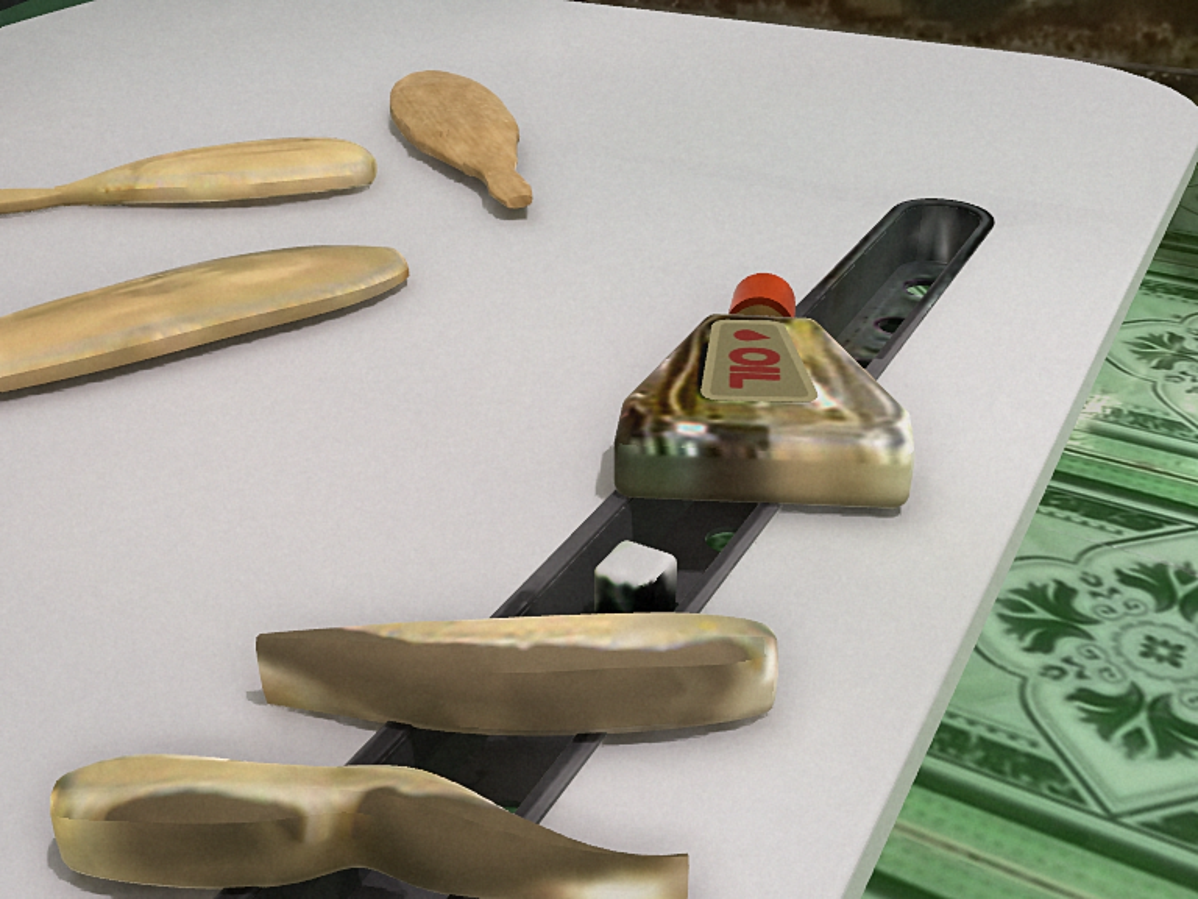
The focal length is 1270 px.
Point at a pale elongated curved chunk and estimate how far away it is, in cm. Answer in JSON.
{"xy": [587, 671], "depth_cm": 13.8}
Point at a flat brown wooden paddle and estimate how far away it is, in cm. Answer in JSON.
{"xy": [464, 117], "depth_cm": 32.2}
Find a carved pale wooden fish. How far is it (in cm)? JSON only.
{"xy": [206, 167], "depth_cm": 29.0}
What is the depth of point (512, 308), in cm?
24.4
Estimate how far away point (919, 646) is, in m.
0.158
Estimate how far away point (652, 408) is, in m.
0.186
